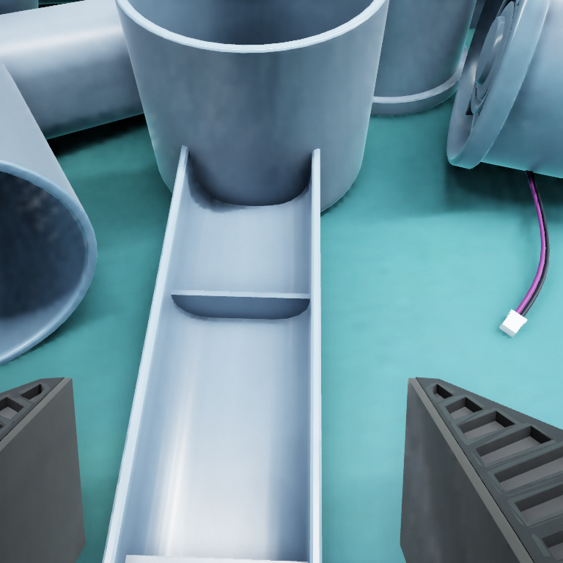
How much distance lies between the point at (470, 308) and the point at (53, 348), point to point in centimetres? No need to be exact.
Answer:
about 10cm
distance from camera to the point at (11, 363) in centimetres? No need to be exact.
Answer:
about 13cm
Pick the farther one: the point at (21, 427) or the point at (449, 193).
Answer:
the point at (449, 193)
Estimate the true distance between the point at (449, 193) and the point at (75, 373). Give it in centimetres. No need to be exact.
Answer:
about 11cm
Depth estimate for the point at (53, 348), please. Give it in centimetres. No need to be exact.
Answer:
about 13cm
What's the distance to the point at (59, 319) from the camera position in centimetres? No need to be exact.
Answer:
about 12cm
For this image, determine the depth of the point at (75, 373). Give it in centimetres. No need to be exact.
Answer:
about 12cm
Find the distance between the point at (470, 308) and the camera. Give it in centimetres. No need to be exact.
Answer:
about 13cm
